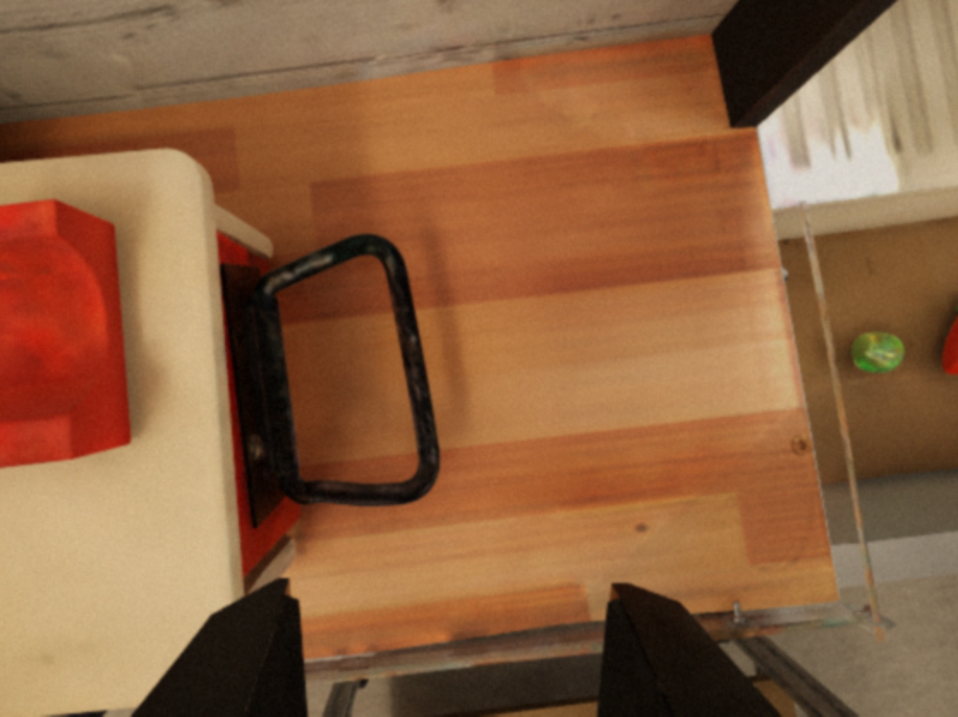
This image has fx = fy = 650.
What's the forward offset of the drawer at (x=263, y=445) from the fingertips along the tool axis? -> Estimated 12.8 centimetres.
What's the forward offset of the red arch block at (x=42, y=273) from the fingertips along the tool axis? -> Estimated 8.4 centimetres.
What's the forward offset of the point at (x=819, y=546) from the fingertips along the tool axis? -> Estimated 15.7 centimetres.
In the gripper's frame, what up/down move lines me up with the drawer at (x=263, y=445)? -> Go 3.9 centimetres down.
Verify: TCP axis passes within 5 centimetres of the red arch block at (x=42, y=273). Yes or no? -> No.
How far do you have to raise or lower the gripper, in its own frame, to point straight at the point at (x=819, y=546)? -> It's 10.2 centimetres down.
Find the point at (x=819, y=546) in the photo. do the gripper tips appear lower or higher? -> The gripper tips are lower in the photo.
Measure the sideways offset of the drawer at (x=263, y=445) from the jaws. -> Close to 6.3 centimetres to the left.
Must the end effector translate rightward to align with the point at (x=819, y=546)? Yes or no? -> Yes.
